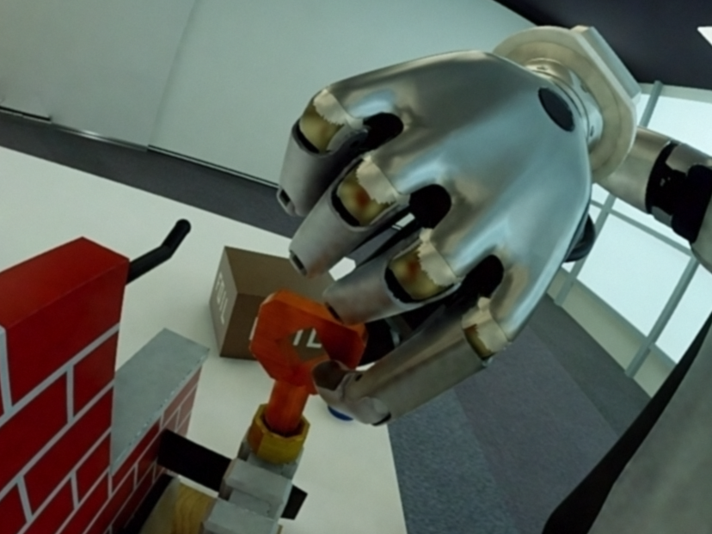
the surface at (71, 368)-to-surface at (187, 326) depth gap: 0.373 m
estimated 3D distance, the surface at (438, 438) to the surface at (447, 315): 1.737 m
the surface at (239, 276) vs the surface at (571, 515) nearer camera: the surface at (239, 276)
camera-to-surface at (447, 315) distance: 0.104 m
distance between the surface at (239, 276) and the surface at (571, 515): 0.531 m
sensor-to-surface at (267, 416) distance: 0.154 m
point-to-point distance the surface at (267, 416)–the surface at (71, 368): 0.091 m
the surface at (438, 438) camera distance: 1.671 m
